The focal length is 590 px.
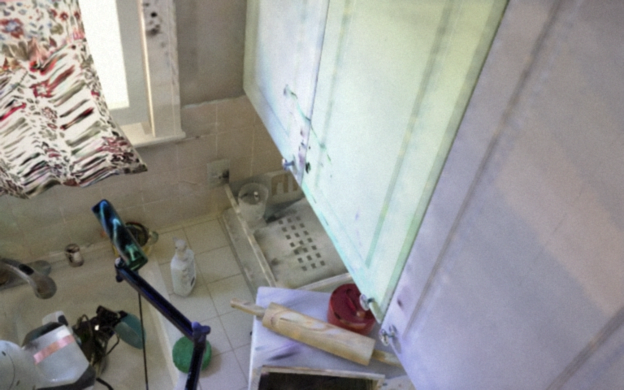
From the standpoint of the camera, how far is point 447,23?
0.74 m

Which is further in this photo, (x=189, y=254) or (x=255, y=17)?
(x=189, y=254)

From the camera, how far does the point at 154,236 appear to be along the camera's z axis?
5.604 feet

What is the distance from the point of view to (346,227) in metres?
1.15

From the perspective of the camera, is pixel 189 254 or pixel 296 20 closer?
pixel 296 20

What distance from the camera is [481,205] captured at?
29.62 inches

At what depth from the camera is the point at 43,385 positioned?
3.809 feet

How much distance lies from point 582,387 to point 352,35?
60.4 cm

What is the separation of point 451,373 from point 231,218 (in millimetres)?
1088

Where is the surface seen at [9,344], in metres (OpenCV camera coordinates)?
(-0.569, 0.282, 1.112)

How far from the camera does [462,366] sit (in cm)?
88.0

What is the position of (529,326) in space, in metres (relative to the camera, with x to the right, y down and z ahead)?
(0.264, 0.160, 0.720)

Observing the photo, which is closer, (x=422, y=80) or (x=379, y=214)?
(x=422, y=80)

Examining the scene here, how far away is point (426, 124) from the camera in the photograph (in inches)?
32.29

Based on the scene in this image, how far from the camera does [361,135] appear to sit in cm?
100.4

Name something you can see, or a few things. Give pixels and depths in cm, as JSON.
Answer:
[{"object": "white soap dispenser bottle", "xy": [184, 286], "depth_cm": 163.4}, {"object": "faucet spout", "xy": [47, 288], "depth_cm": 142.6}, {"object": "rolling pin", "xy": [331, 335], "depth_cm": 135.0}, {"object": "dish rack", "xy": [256, 188], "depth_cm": 184.1}]

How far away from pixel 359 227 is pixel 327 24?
0.37 m

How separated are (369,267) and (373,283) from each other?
31mm
